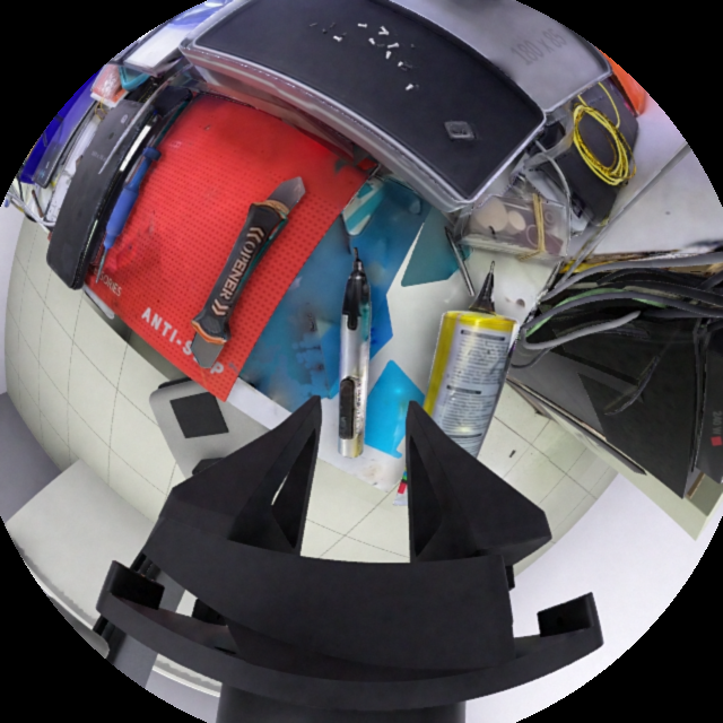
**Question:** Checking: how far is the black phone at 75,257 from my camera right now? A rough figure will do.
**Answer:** Approx. 12 cm.

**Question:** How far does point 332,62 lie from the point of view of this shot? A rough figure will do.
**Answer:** Approx. 7 cm.

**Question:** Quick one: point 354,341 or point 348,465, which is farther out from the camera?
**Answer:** Point 348,465.

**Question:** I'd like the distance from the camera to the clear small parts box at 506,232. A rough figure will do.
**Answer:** Approx. 13 cm.

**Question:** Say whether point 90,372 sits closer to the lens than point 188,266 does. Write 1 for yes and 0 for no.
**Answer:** 0

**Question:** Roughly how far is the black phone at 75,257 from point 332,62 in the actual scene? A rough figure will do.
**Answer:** Approx. 24 cm.

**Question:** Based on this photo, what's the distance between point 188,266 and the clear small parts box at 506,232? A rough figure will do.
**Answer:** Approx. 21 cm.

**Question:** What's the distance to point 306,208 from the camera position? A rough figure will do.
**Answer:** Approx. 15 cm.

